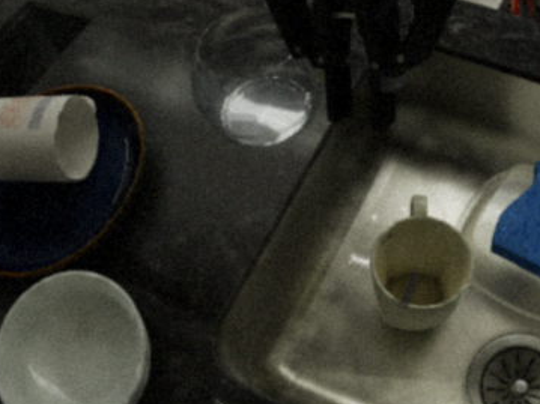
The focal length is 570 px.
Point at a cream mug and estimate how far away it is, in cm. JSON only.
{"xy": [414, 242], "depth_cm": 56.0}
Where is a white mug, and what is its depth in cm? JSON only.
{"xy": [8, 129], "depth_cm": 44.7}
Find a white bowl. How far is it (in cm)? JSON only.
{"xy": [62, 353], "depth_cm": 42.0}
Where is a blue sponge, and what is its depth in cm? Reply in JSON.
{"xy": [533, 230], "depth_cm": 54.7}
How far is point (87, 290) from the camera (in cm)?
42.5
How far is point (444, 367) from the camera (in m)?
0.56
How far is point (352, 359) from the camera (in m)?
0.56
